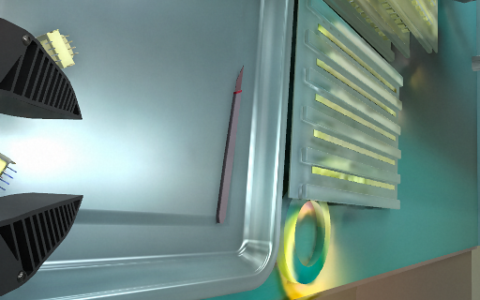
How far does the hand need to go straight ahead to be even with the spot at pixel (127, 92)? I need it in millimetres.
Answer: 73
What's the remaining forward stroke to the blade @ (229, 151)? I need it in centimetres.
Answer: 15.0
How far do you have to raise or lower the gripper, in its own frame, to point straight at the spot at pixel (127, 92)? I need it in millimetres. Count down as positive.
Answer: -39
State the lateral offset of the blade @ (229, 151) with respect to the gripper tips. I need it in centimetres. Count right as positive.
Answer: 5.7
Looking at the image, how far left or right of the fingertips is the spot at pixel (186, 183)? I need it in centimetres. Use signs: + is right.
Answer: 3.1
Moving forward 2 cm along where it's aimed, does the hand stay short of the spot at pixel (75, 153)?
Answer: Yep.
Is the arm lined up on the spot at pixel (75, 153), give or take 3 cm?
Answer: Yep.
